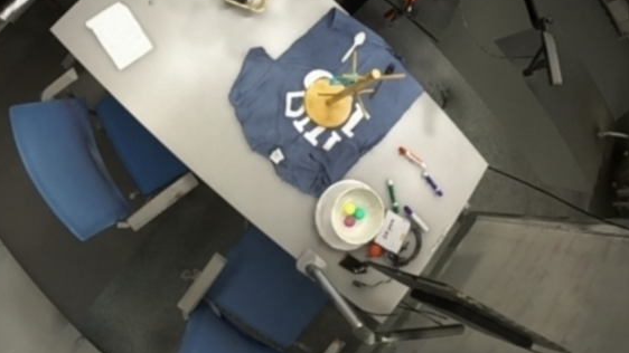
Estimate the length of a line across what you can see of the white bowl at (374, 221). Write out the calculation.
True size ≈ 18.0 cm
Edges: (357, 186), (357, 243)
Apparent size = 243 - 186 = 57 px
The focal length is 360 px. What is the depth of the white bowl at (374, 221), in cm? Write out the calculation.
Depth = focal length × true size / apparent size = 360 × 18.0 / 57 = 113.7 cm
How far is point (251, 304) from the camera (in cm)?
132.0
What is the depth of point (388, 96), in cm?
122.6
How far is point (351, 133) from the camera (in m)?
1.17
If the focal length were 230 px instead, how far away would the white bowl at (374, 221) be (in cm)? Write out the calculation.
Depth = focal length × true size / apparent size = 230 × 18.0 / 57 = 72.6 cm
